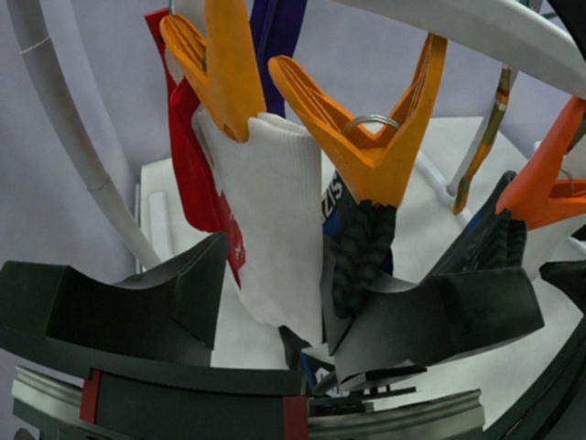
Query: In terms of distance to the camera, which is greater: the striped sock seen at (x=478, y=156) or the white sock seen at (x=274, y=154)?
a) the white sock
b) the striped sock
Result: b) the striped sock
Query: Compute the depth of the hanger stand seen at (x=38, y=66) in camera coordinates.
a) 174 mm
b) 543 mm
c) 98 mm
d) 307 mm
Result: c) 98 mm
Query: When you look at this picture and think about how far things are from the camera, which would you say is nearer, the surface at (x=337, y=180) or the white clip hanger seen at (x=535, y=193)?
a) the white clip hanger seen at (x=535, y=193)
b) the surface at (x=337, y=180)
Result: a) the white clip hanger seen at (x=535, y=193)
Query: Which is more close to camera, the surface at (x=313, y=174) or the surface at (x=90, y=247)?
a) the surface at (x=313, y=174)
b) the surface at (x=90, y=247)
Result: a) the surface at (x=313, y=174)
